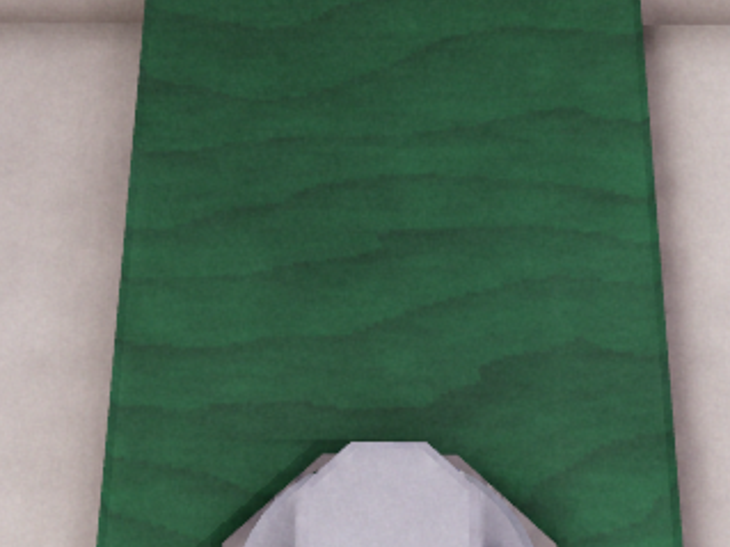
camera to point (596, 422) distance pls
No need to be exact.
That's 15 centimeters.
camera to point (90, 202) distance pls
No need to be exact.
That's 18 centimeters.
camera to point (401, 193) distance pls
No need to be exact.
That's 16 centimeters.
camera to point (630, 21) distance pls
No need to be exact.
That's 18 centimeters.
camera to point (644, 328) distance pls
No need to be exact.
That's 16 centimeters.
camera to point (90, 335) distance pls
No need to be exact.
That's 17 centimeters.
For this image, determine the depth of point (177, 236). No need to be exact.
Looks like 16 centimeters.
